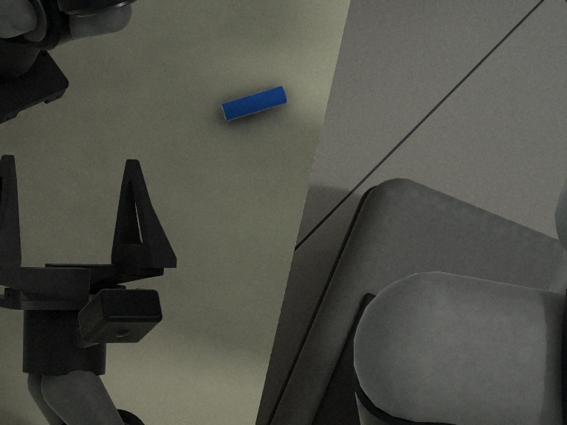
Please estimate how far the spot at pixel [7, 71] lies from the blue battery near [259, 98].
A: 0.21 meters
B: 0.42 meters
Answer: A
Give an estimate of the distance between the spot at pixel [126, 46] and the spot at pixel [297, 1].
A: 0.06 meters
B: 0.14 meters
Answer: B
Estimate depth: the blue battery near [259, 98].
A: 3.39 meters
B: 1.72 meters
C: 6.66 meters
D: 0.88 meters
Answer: B
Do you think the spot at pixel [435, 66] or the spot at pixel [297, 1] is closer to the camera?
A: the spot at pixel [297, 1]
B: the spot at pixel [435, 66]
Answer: A
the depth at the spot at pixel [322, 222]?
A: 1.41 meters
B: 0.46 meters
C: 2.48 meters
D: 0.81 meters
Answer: C
